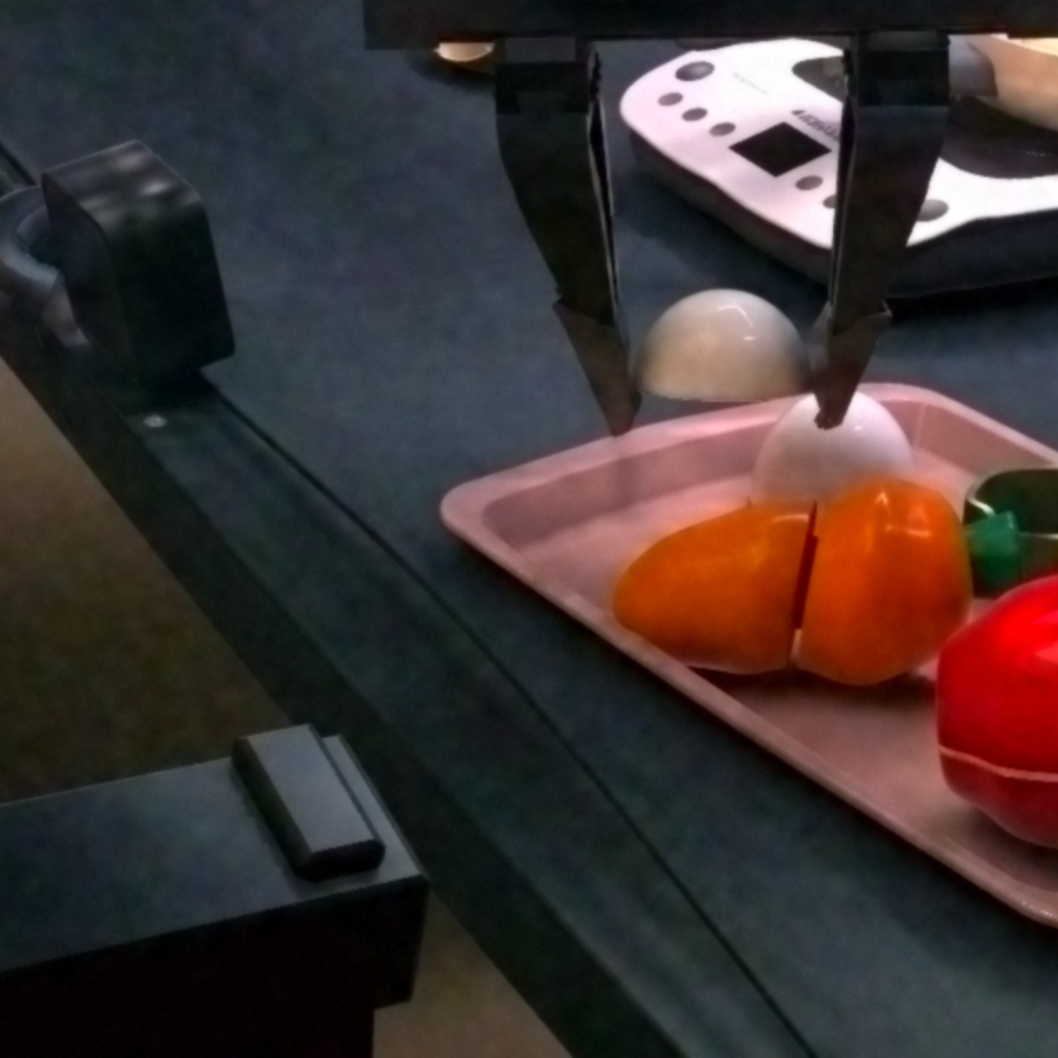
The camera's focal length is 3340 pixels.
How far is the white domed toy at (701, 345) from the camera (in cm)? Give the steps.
Real span ~ 3.6 cm
Opposite edges: (641, 345), (804, 345)
Span in pixels = 804 - 641 = 163 px
Depth = focal length * real span / span in pixels = 3340 * 3.6 / 163 = 73.8 cm
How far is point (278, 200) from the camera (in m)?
0.959
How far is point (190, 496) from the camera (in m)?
0.775
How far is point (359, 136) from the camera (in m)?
1.017
